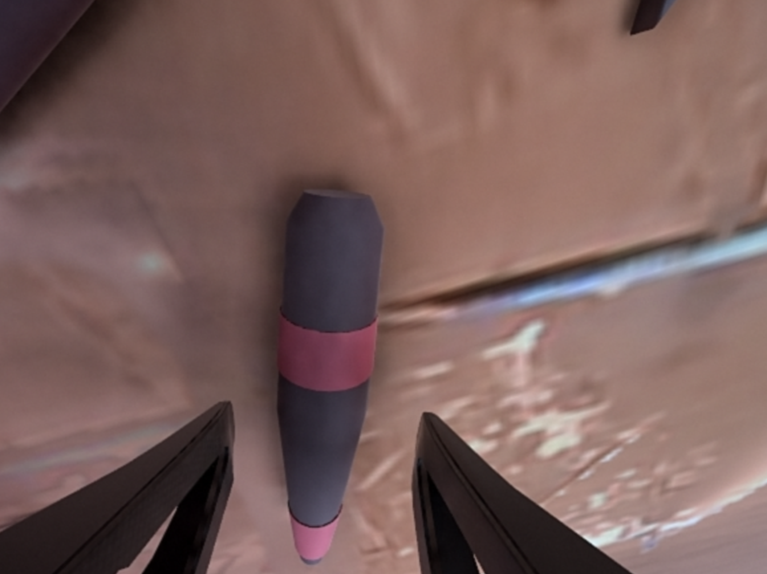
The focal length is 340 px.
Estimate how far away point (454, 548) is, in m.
0.079
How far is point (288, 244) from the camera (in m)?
0.079
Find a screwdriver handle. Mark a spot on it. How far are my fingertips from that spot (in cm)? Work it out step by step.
Where the fingertips would meet: at (323, 427), depth ≈ 9.8 cm
Screwdriver handle: at (325, 326), depth ≈ 8.1 cm
Forward = object depth − fingertip depth = 8.1 − 9.8 = -1.7 cm
Right of the fingertips ≈ 0.1 cm
Down from the fingertips ≈ -2.9 cm
Total distance = √(forward² + right² + down²) = √((-1.7)² + 0.1² + (-2.9)²) = 3.4 cm
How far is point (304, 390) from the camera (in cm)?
8.9
